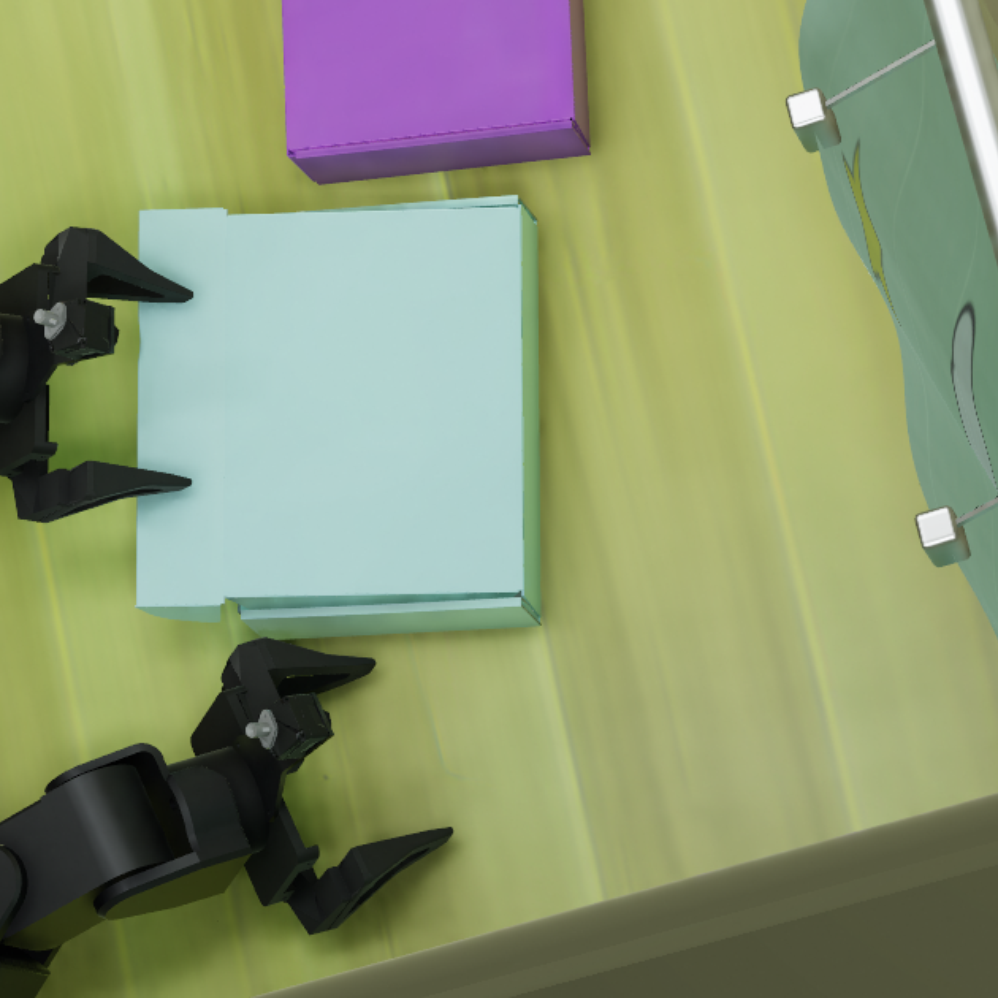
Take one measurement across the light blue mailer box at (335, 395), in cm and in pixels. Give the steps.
Real size ≈ 22.9 cm
Opposite edges: (334, 209), (338, 636)
Apparent size = √((338 − 334)² + (636 − 209)²) = 427 px
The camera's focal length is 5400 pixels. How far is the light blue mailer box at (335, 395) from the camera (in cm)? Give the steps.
Depth = focal length × real size ÷ apparent size = 5400 × 22.9 ÷ 427 = 289.6 cm
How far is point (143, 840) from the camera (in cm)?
276.0
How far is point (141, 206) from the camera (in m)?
2.995
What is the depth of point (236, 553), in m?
2.850
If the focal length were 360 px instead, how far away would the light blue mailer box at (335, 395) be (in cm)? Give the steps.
Depth = focal length × real size ÷ apparent size = 360 × 22.9 ÷ 427 = 19.3 cm
